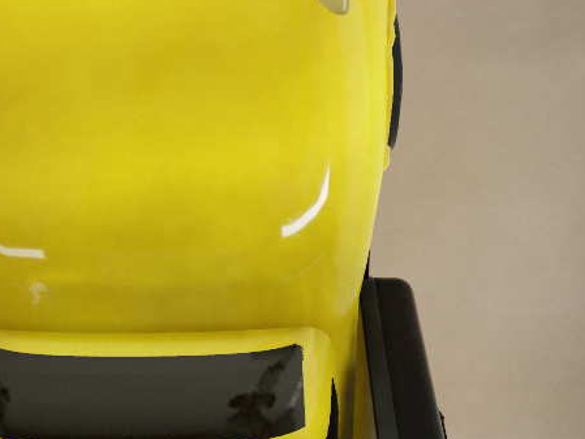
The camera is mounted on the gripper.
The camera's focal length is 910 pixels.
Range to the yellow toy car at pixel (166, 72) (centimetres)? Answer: 7.2 cm
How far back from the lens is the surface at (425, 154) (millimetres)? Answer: 240 mm
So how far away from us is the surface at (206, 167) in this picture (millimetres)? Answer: 75 mm
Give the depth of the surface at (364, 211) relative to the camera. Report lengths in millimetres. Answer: 81 mm
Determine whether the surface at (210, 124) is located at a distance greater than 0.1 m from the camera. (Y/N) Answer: N
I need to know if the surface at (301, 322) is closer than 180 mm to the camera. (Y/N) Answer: Y
